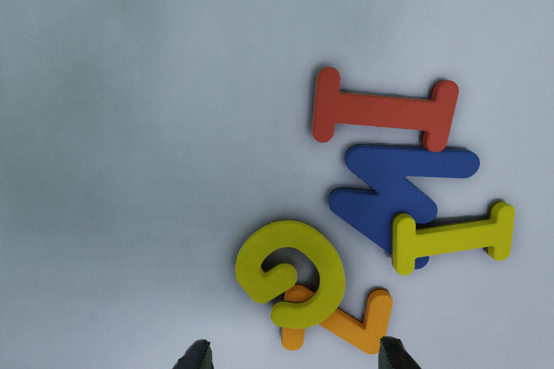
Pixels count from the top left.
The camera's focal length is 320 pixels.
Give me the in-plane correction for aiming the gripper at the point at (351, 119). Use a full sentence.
To face the point at (351, 119) head-on, the hand should translate 1.8 centimetres to the right and 5.7 centimetres up.
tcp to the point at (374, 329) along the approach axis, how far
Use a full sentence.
In the pointing direction, the distance still to close between the jaws and the point at (374, 329) is 3.2 centimetres.
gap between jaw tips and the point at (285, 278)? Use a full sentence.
Measured from the fingertips, the point at (285, 278) is 3.1 centimetres away.
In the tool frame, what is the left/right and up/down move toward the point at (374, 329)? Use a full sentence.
It's 3.3 centimetres to the right and 3.0 centimetres down in the gripper's frame.
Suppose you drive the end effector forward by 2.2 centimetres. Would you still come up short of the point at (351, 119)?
yep
